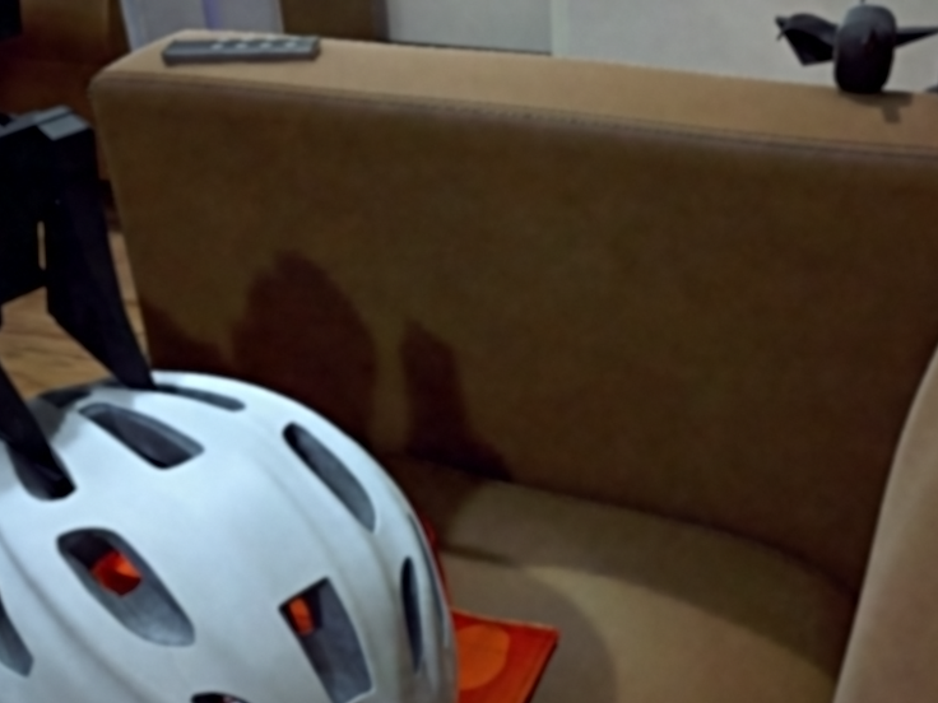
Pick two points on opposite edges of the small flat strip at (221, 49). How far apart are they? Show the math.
True span ~ 9.4 cm
Edges: (162, 51), (317, 48)
Apparent span = sqrt((317 - 162)**2 + (51 - 48)**2) = 155 px
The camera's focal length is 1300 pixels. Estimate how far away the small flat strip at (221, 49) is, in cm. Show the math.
Depth = focal length * true span / apparent span = 1300 * 9.4 / 155 = 78.8 cm
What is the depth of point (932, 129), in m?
0.671
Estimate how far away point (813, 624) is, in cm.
75.0
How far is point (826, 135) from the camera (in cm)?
67.1
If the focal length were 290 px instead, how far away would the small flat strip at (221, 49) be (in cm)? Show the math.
Depth = focal length * true span / apparent span = 290 * 9.4 / 155 = 17.6 cm
